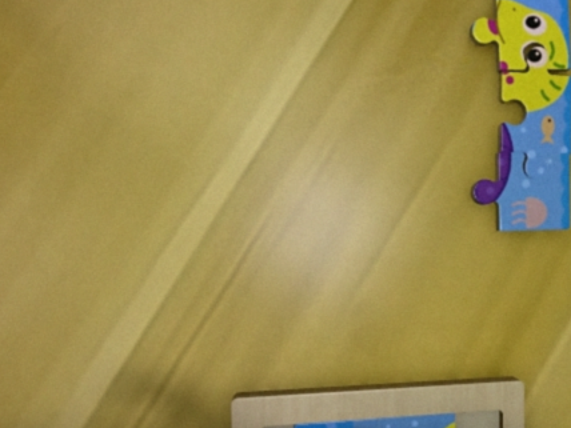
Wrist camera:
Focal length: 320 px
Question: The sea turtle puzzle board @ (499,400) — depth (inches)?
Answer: ~4.3 inches.

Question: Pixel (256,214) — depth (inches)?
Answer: ~4.6 inches.

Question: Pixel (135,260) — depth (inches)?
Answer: ~4.6 inches.

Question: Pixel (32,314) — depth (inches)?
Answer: ~4.5 inches.

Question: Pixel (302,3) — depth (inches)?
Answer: ~4.8 inches.

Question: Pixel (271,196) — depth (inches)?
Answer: ~4.6 inches.

